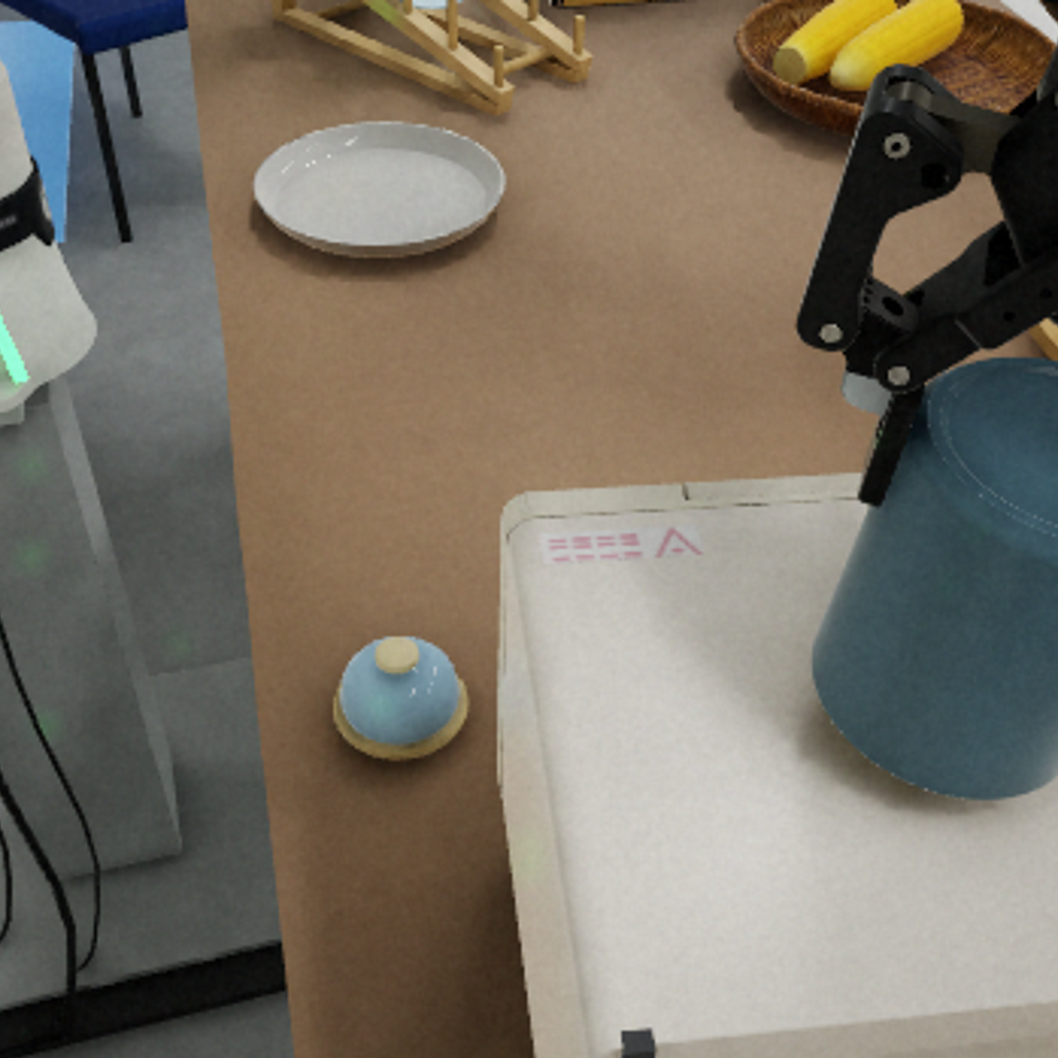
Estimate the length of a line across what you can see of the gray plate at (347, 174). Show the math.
Actual size ≈ 18.5 cm
Edge pixels: (255, 189), (503, 189)
Apparent size = 503 - 255 = 248 px
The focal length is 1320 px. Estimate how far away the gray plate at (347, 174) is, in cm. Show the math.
Depth = focal length * actual size / apparent size = 1320 * 18.5 / 248 = 98.5 cm
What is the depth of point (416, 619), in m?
0.70
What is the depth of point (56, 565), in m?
1.11
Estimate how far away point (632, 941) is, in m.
0.34
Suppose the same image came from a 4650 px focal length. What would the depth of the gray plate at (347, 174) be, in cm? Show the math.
Depth = focal length * actual size / apparent size = 4650 * 18.5 / 248 = 346.9 cm
